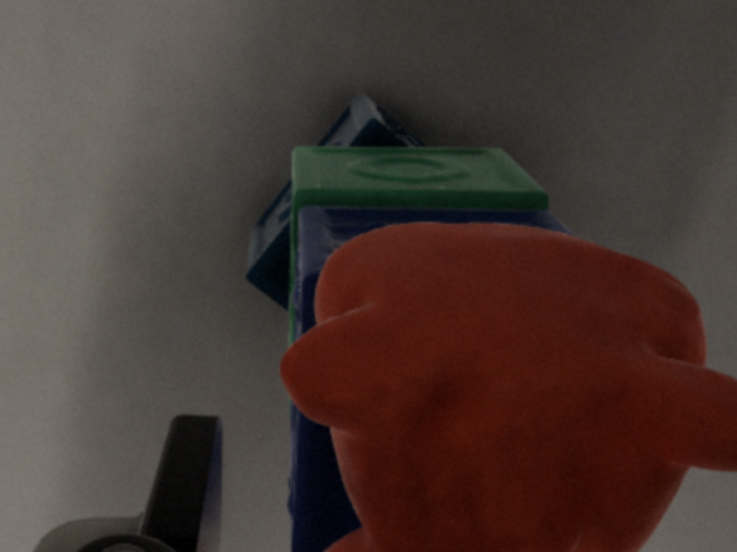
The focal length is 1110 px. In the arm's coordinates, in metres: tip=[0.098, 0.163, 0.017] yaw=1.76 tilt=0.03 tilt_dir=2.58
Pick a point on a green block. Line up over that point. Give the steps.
Green block: at (401, 174)
Spot straight below the gripper: (490, 420)
Offset right in the image ≈ -0.009 m
Offset up in the image ≈ 0.024 m
Image right, in the arm's axes = (cos(yaw), sin(yaw)) = (cos(1.76), sin(1.76)) = (-0.188, 0.982)
Image up, in the arm's axes = (-sin(yaw), cos(yaw)) = (-0.982, -0.188)
Move = offset right * image right + offset up * image up = -0.009 * (-0.188, 0.982) + 0.024 * (-0.982, -0.188) = (-0.022, -0.013) m
Target = tip + move = (0.098, 0.163) + (-0.022, -0.013) = (0.076, 0.150) m
Distance to move = sqrt((-0.022)^2 + (-0.013)^2) = 0.026 m
Lined up already (within 0.02 m)? 0.026 >= 0.02, so no
